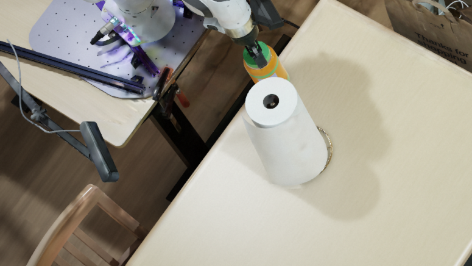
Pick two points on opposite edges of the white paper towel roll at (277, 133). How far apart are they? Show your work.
Physical size ≈ 16.4 cm
Edge pixels: (253, 145), (311, 117)
Size in pixels = √((311 - 253)² + (145 - 117)²) = 64 px
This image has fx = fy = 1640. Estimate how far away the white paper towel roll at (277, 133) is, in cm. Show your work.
Depth = focal length · physical size / size in pixels = 1640 · 16.4 / 64 = 420.2 cm
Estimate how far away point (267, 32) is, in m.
5.44
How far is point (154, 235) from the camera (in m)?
4.35
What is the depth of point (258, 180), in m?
4.35
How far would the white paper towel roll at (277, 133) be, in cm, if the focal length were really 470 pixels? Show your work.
Depth = focal length · physical size / size in pixels = 470 · 16.4 / 64 = 120.4 cm
